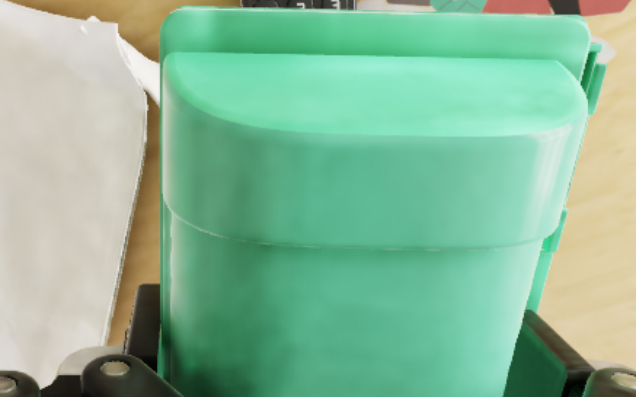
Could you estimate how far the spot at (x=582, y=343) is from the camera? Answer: 30.2 centimetres
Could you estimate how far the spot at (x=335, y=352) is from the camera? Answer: 10.8 centimetres
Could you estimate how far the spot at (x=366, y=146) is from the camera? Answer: 9.8 centimetres
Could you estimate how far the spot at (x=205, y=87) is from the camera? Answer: 10.6 centimetres
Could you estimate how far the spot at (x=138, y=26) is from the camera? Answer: 23.5 centimetres
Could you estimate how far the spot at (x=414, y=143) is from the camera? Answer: 9.9 centimetres
